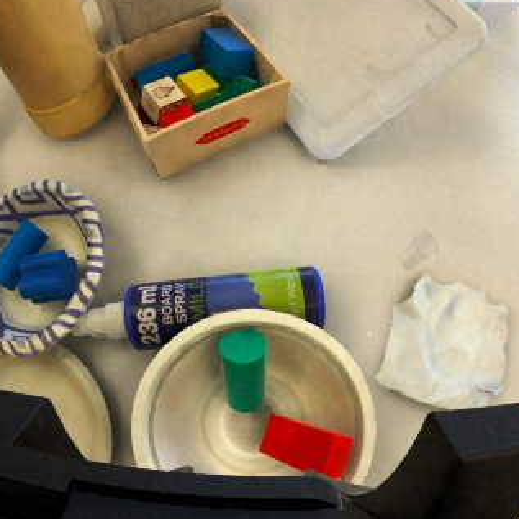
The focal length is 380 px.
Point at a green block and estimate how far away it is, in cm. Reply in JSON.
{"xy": [243, 380], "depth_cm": 23.3}
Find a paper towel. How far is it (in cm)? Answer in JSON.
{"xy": [441, 333], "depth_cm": 30.1}
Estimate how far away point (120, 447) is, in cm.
26.8
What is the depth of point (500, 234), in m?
0.333
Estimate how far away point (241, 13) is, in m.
0.356
